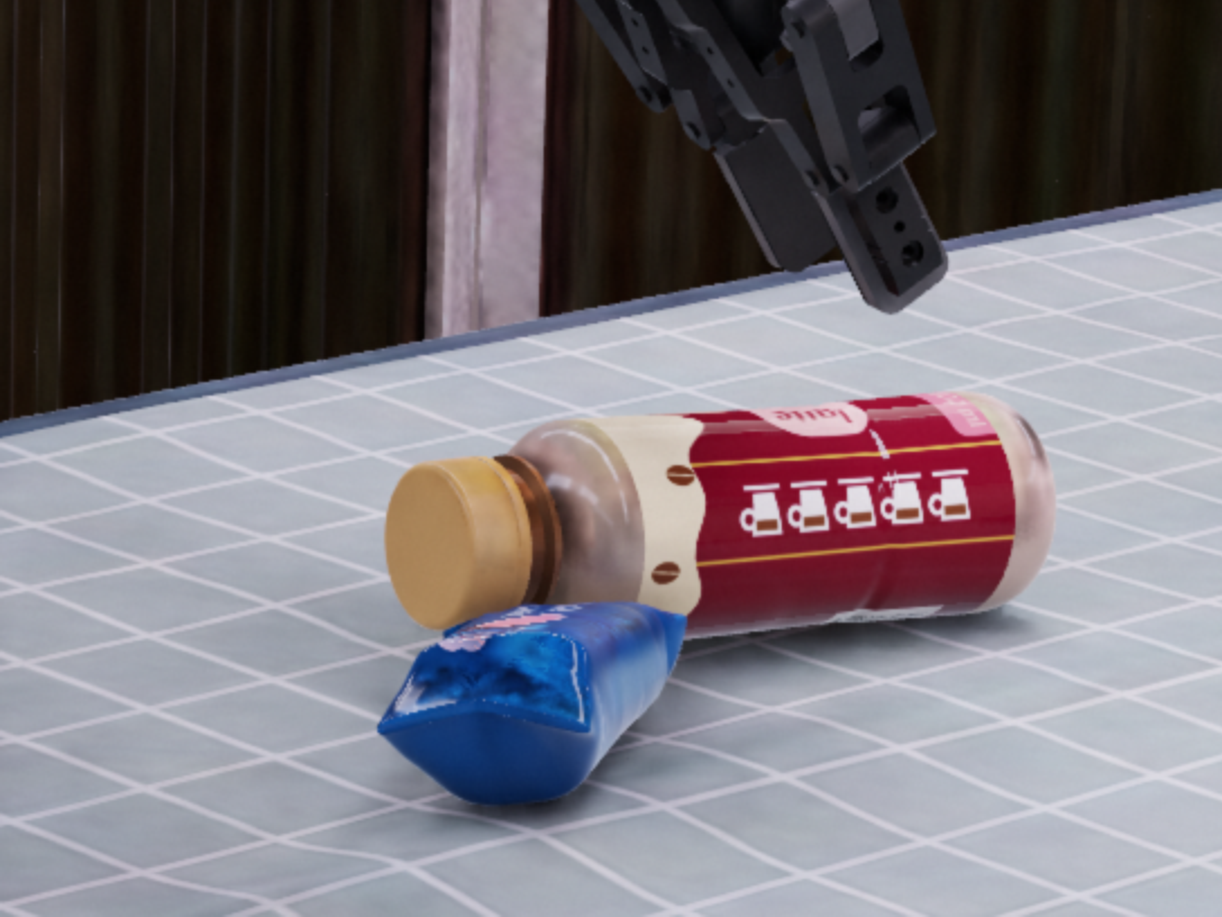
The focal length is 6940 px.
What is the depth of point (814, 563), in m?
1.68
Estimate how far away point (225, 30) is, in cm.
243.3
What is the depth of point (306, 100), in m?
2.48
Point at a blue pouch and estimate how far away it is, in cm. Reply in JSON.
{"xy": [515, 677], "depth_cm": 153.8}
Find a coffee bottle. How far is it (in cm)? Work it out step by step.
Location: (812, 529)
Opposite edges: (769, 409), (785, 626)
Size in pixels = sqrt((785 - 769)**2 + (626 - 409)**2) = 218 px
Actual size ~ 5.3 cm
Distance from the camera = focal length * actual size / size in pixels = 6940 * 5.3 / 218 = 168.7 cm
